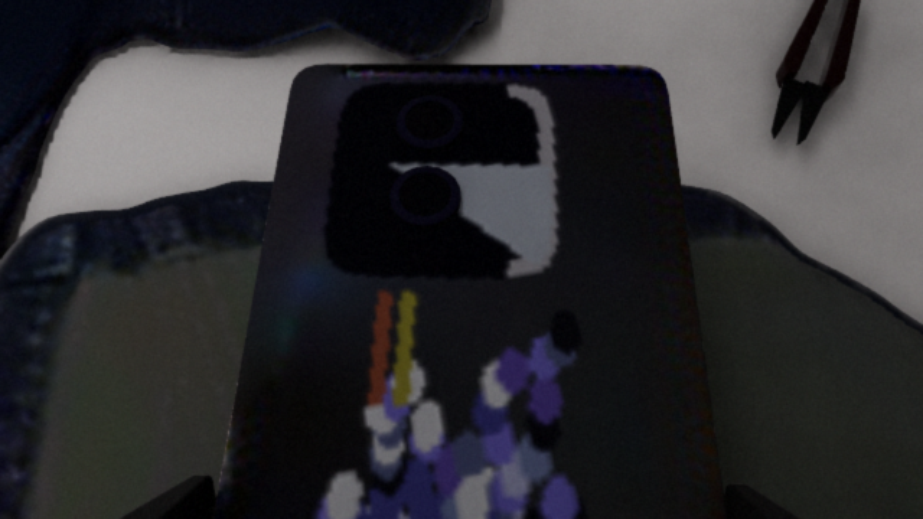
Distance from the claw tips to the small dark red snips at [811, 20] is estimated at 9 inches.
